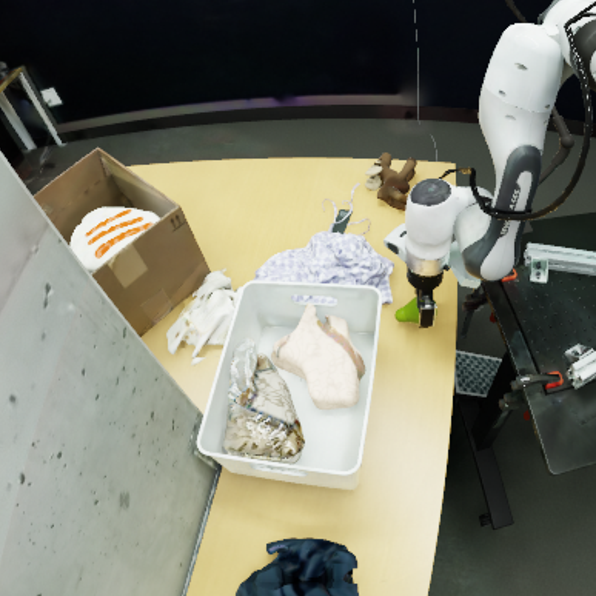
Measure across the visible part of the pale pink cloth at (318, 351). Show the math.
True size: about 19.1 cm
Edge pixels: (296, 328), (358, 392)
Apparent size = sqrt((358 - 296)^2 + (392 - 328)^2) = 89 px
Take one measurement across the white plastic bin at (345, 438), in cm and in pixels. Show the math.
True size: about 39.8 cm
Edge pixels: (275, 478), (303, 282)
Apparent size = sqrt((303 - 275)^2 + (478 - 282)^2) = 198 px
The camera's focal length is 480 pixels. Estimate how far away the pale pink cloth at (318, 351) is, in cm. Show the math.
Distance from the camera = focal length * true size / apparent size = 480 * 19.1 / 89 = 103.0 cm
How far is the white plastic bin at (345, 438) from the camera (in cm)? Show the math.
Distance from the camera = focal length * true size / apparent size = 480 * 39.8 / 198 = 96.5 cm
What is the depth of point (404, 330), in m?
1.054
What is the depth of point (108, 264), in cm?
99.8
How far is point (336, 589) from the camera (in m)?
0.687
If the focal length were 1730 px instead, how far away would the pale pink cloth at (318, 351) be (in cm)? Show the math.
Distance from the camera = focal length * true size / apparent size = 1730 * 19.1 / 89 = 371.3 cm
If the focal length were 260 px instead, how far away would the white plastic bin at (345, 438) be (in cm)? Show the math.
Distance from the camera = focal length * true size / apparent size = 260 * 39.8 / 198 = 52.3 cm
